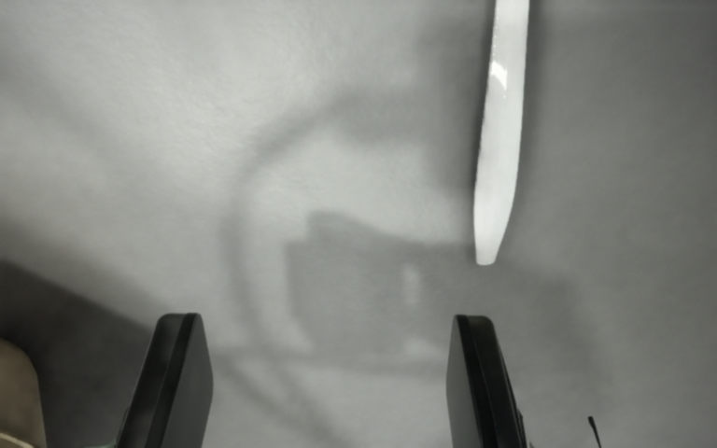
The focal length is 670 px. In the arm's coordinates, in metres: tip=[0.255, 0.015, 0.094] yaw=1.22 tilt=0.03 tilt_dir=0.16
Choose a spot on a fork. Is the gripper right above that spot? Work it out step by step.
Fork: at (502, 163)
Spot straight below the gripper: (332, 192)
Gap right in the image: about 0.039 m
Gap up in the image: about 0.014 m
Image right, in the arm's axes = (cos(yaw), sin(yaw)) = (cos(1.22), sin(1.22)) = (0.344, 0.939)
Image up, in the arm's axes = (-sin(yaw), cos(yaw)) = (-0.939, 0.344)
Move = gap right * image right + gap up * image up = 0.039 * (0.344, 0.939) + 0.014 * (-0.939, 0.344) = (0.000, 0.041) m
Target = tip + move = (0.255, 0.015) + (0.000, 0.041) = (0.255, 0.056) m
Length of the move = sqrt(0.000^2 + 0.041^2) = 0.041 m
Lined up (within 0.02 m)? 0.041 >= 0.02, so no
